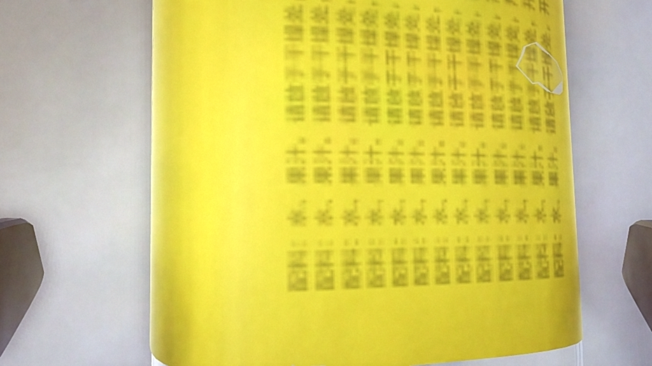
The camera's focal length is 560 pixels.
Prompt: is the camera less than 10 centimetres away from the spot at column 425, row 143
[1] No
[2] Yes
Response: [2] Yes

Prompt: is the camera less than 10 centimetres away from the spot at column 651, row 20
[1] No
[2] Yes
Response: [1] No

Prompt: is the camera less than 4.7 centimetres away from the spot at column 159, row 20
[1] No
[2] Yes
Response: [1] No

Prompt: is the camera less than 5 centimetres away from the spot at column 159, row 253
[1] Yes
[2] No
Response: [2] No

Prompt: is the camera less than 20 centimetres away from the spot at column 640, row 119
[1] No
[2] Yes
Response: [2] Yes

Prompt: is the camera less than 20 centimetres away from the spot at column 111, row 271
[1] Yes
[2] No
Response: [1] Yes

